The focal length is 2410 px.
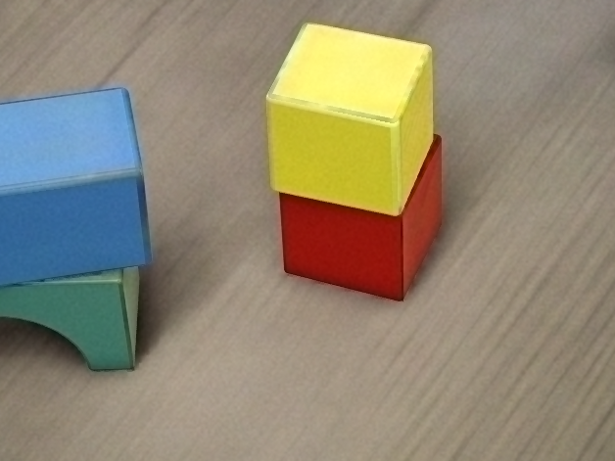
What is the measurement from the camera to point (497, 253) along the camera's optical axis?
0.58 m

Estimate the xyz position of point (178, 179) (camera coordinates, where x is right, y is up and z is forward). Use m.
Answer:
(-0.032, 0.013, 0.599)

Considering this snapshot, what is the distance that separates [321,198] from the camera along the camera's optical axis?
0.55 metres

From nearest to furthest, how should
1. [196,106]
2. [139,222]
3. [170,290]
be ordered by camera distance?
[139,222]
[170,290]
[196,106]

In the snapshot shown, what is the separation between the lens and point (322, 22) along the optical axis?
0.64 meters

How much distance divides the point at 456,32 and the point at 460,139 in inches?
1.65

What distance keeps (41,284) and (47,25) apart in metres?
0.13

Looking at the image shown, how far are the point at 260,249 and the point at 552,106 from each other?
8.9 centimetres

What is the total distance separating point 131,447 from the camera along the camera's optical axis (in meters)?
0.54

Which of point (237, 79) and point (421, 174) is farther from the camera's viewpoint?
point (237, 79)

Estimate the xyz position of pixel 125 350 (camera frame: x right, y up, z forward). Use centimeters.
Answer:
(-4.1, -2.7, 54.8)

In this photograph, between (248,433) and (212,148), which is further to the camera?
(212,148)

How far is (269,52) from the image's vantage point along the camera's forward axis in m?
0.63

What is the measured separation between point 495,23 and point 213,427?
156 mm

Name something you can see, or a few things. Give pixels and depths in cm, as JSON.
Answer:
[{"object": "yellow cube", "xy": [341, 95], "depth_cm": 53.1}, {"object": "blue bar", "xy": [19, 158], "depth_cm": 51.9}, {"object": "green block", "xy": [105, 316], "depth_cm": 54.0}]

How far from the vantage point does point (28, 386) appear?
55.1 cm

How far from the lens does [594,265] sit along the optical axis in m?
0.57

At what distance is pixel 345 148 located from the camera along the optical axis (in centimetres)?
53.3
